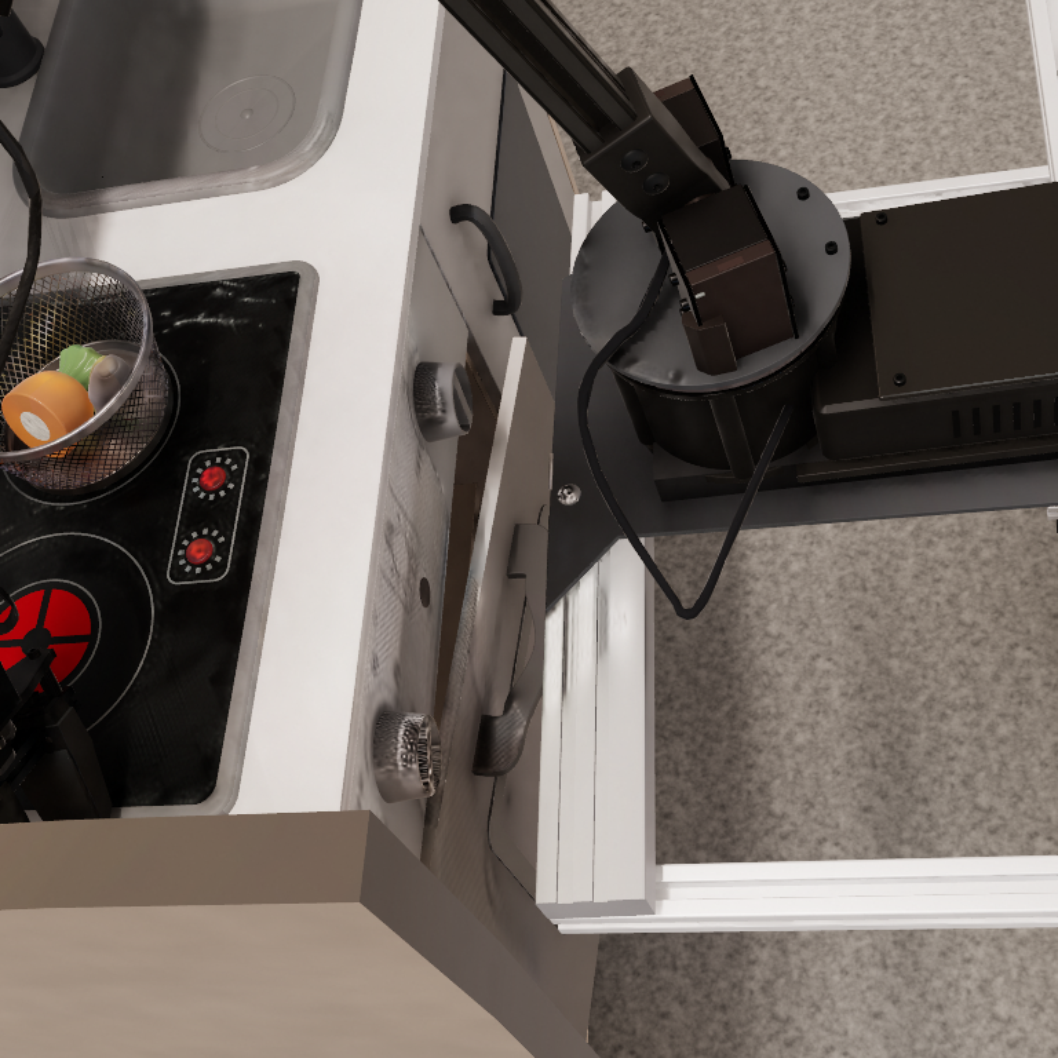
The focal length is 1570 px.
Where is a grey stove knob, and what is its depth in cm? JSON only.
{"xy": [394, 769], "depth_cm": 65.9}
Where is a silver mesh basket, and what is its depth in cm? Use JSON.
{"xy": [106, 455], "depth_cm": 68.5}
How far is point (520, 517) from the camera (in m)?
0.836
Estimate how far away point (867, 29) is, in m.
1.661
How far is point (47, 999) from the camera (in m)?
0.560
